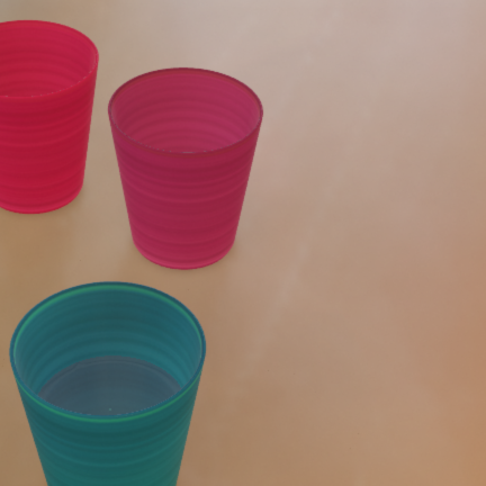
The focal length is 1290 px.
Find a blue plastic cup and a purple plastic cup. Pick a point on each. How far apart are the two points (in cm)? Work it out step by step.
Blue plastic cup: at (141, 343), depth ≈ 54.1 cm
Purple plastic cup: at (186, 115), depth ≈ 67.0 cm
Offset in the image plane ≈ 10.9 cm
Depth offset = 67.0 - 54.1 = 12.9 cm
Straight-line distance = sqrt(offset in the image plane^2 + depth offset^2) = sqrt(10.9^2 + 12.9^2) = 16.9 cm
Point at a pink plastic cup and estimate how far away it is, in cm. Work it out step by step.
Position in the image: (8, 69)
Edges: (23, 20), (23, 213)
Size in the image = 213 - 20 = 193 px
True size ≈ 10.3 cm
Distance from the camera = focal length * true size / size in the image = 1290 * 10.3 / 193 = 68.8 cm
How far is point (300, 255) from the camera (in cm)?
67.5
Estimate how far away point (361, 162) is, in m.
0.74
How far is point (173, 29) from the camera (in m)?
0.85
